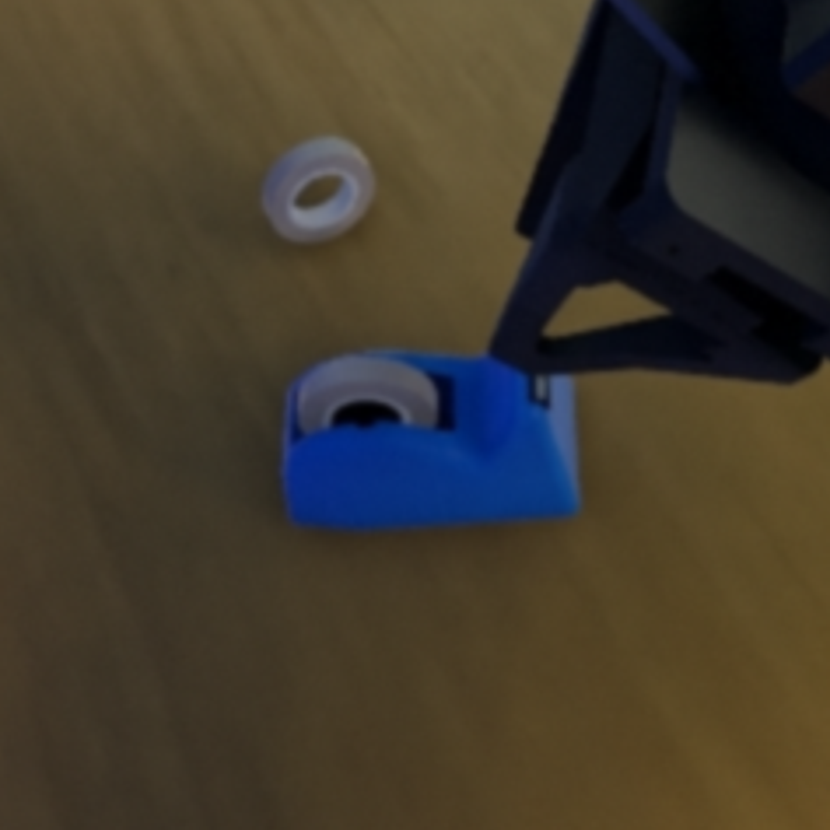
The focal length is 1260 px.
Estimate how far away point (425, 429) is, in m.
0.43
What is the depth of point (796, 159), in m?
0.23
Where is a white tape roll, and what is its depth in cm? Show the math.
Position in the image: (295, 176)
Edges: (269, 213), (367, 164)
Size in pixels = √((367 − 269)² + (213 − 164)²) = 110 px
Real size ≈ 4.3 cm
Depth = focal length × real size ÷ size in pixels = 1260 × 4.3 ÷ 110 = 49.3 cm
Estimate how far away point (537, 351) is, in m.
0.31
